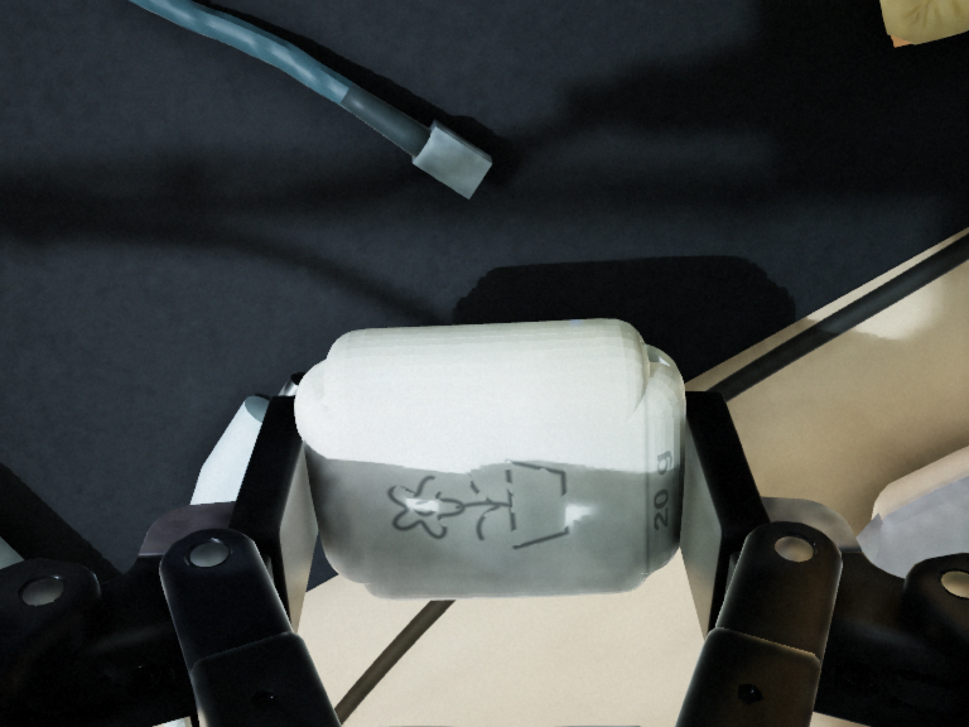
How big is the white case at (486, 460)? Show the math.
Physical size ≈ 5.6 cm
Opposite edges: (308, 469), (684, 452)
Apparent size = √((684 − 308)² + (469 − 452)²) = 376 px
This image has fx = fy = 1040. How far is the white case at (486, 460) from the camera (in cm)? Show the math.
Distance from the camera = focal length × physical size ÷ apparent size = 1040 × 5.6 ÷ 376 = 15.5 cm
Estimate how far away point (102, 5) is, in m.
0.169
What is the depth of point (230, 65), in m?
0.174
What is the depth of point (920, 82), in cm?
17.8
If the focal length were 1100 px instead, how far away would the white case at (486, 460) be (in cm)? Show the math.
Distance from the camera = focal length × physical size ÷ apparent size = 1100 × 5.6 ÷ 376 = 16.4 cm
